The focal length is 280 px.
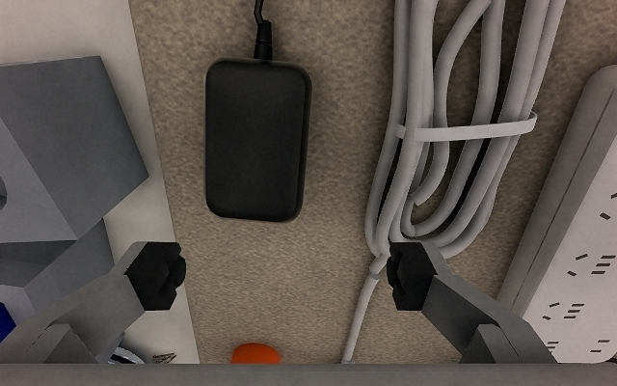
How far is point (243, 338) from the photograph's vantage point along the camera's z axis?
0.263 m

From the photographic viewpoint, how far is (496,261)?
20.5 cm

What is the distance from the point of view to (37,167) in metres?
0.141

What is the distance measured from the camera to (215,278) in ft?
0.731

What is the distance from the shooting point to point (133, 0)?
0.131m

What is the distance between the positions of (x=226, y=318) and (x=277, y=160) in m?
0.188

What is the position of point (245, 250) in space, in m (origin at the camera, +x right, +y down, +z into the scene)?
(-0.047, 0.043, 0.207)

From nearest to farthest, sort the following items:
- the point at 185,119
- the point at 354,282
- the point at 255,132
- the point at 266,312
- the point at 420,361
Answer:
the point at 255,132 < the point at 185,119 < the point at 354,282 < the point at 266,312 < the point at 420,361

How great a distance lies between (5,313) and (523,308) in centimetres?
36.5

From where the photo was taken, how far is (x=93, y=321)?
0.079m

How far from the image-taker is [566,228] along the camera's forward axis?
0.504ft

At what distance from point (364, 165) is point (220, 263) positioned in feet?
0.438

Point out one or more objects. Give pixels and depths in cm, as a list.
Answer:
- white coiled power cord (422,130): 13.2 cm
- black power adapter (243,122): 12.2 cm

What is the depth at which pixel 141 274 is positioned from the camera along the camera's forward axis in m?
0.085

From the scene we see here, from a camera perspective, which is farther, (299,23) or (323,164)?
(323,164)

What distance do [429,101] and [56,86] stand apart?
0.649 ft

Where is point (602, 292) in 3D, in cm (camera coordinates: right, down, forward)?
(18.7, 6.4, 17.6)

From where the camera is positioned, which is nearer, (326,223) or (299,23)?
(299,23)
